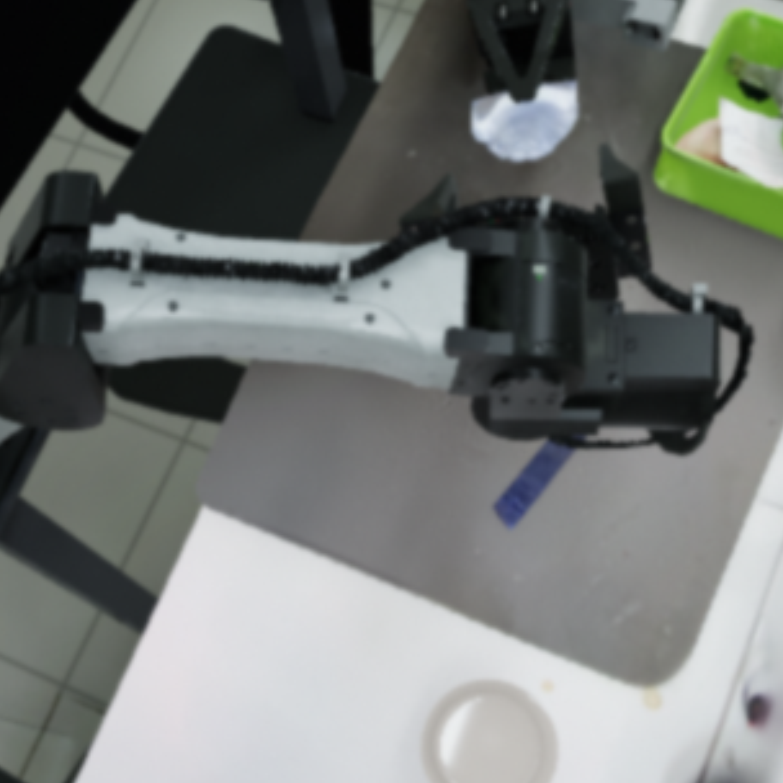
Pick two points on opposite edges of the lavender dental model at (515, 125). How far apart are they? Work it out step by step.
Real size ~ 7.0 cm
Edges: (474, 134), (576, 114)
Size in pixels = sqrt((576 - 474)**2 + (134 - 114)**2) = 104 px
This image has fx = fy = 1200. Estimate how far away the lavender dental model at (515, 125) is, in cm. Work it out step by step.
Depth = focal length * real size / size in pixels = 1200 * 7.0 / 104 = 80.8 cm
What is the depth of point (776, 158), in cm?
93.9
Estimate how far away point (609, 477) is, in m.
0.906
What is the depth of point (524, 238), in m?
0.573
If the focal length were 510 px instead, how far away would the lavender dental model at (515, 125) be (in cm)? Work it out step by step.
Depth = focal length * real size / size in pixels = 510 * 7.0 / 104 = 34.3 cm
